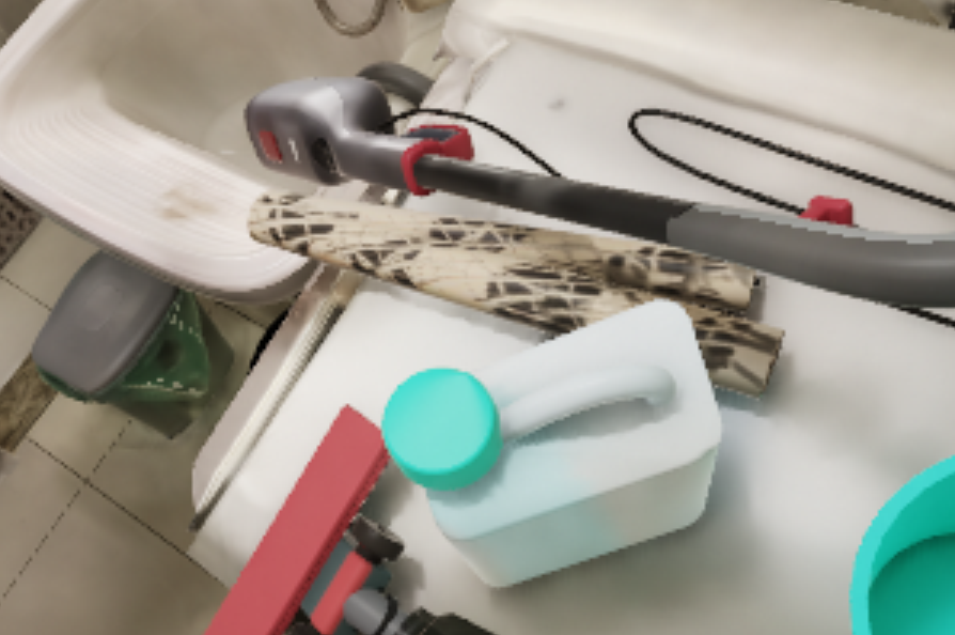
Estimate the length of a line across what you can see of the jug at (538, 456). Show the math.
True size: about 15.9 cm
Edge pixels: (426, 494), (714, 398)
Apparent size = sqrt((714 - 426)^2 + (494 - 398)^2) = 304 px
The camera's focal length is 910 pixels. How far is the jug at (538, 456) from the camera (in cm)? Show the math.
Distance = focal length * true size / apparent size = 910 * 15.9 / 304 = 47.6 cm
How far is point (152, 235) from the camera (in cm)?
99.7
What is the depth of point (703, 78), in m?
0.691
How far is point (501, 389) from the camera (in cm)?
50.5
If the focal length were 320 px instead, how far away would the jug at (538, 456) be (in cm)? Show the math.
Distance = focal length * true size / apparent size = 320 * 15.9 / 304 = 16.7 cm
